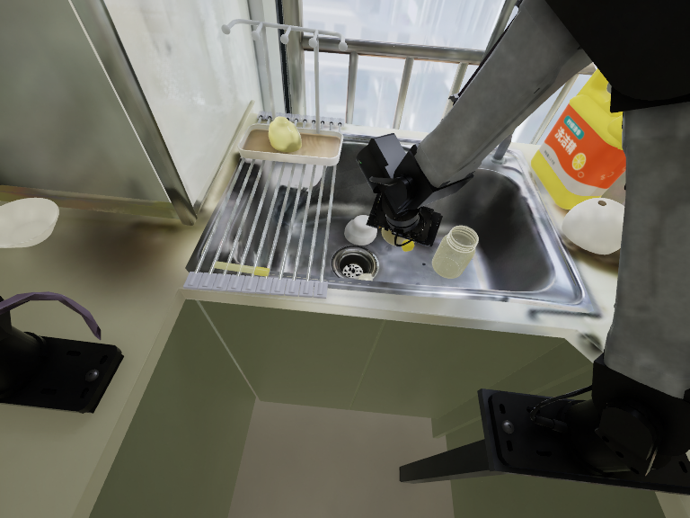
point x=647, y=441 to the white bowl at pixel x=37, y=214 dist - 77.0 centimetres
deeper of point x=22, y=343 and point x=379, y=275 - point x=379, y=275
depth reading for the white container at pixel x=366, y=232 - 73.8 centimetres
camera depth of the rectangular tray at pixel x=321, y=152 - 61.6 centimetres
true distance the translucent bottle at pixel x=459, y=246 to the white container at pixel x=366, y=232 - 21.4 centimetres
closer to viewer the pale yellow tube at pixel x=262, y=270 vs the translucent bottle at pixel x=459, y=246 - the pale yellow tube
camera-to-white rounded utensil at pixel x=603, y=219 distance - 49.8 centimetres
